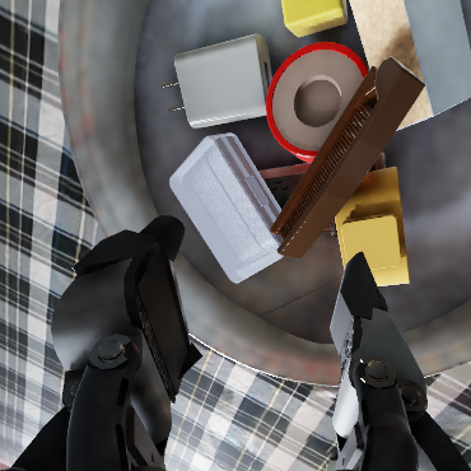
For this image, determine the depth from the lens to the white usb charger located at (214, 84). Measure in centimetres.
19.0cm
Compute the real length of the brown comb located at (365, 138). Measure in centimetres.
9.4cm
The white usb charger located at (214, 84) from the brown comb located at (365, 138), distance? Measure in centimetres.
9.7cm
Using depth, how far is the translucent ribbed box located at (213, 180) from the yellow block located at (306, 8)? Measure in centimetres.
9.3cm
